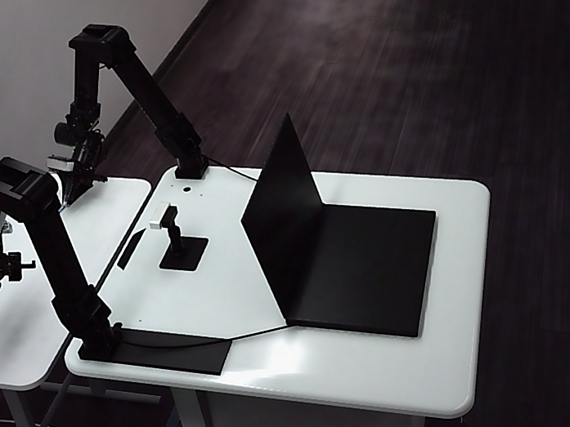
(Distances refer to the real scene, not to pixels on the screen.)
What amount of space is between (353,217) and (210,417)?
575 mm

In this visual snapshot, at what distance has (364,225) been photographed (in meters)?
2.05

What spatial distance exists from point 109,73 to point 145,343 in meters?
2.17

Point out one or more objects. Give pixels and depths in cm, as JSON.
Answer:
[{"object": "dark rectangular slab", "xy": [336, 270], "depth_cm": 194.0}]

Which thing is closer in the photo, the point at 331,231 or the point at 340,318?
the point at 340,318

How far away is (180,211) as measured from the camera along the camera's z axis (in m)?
2.19

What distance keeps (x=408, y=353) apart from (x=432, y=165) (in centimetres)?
182.4

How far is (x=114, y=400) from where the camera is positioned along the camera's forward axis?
8.953 ft

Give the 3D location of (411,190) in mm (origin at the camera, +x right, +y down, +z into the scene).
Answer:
(294, -53, 2168)

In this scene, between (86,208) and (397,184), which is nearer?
(397,184)

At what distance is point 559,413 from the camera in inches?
99.92

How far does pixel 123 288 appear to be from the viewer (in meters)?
1.99

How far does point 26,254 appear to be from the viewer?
2.24 m

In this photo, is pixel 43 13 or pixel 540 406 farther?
pixel 43 13

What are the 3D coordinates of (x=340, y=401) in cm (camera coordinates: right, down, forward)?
(10.1, 34.1, 170.8)

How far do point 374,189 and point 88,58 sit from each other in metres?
0.74

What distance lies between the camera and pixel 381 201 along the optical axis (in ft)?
7.04

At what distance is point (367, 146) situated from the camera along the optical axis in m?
3.65
